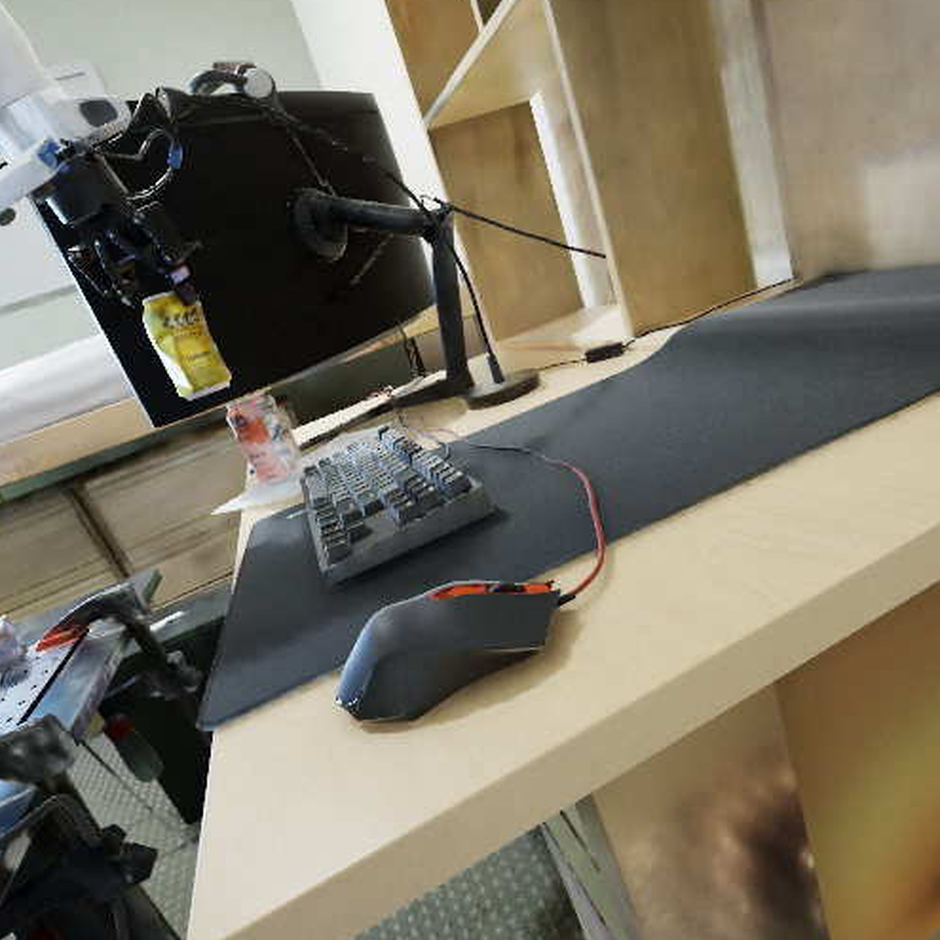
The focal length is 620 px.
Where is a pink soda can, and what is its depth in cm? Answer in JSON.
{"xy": [272, 445], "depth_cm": 84.1}
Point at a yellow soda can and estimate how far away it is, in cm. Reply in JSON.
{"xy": [168, 314], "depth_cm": 71.2}
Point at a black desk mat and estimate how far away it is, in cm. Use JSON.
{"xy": [764, 382], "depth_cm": 55.5}
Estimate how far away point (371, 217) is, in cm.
96.1
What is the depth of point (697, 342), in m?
0.73
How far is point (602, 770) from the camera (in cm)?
25.2
